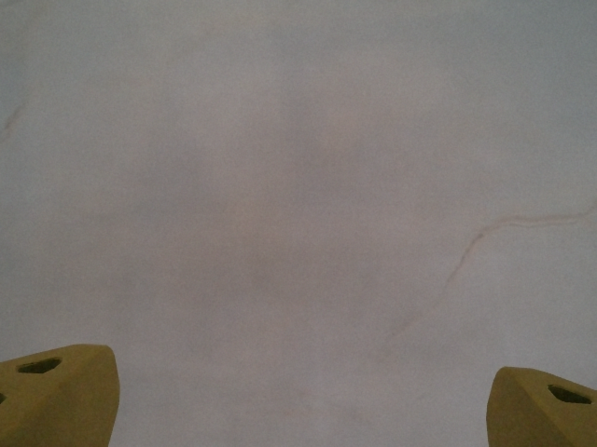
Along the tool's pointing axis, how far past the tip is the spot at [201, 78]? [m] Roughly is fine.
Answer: 0.18m
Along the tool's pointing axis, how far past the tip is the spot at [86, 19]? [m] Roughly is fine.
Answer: 0.20m
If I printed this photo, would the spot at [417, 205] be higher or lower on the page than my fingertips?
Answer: higher
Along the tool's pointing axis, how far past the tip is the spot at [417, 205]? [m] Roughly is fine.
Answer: 0.13m
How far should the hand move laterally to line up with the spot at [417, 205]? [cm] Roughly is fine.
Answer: right by 4cm
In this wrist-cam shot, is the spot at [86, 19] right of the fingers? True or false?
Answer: false
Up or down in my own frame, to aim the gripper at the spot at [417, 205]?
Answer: down
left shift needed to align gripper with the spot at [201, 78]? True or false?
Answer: true
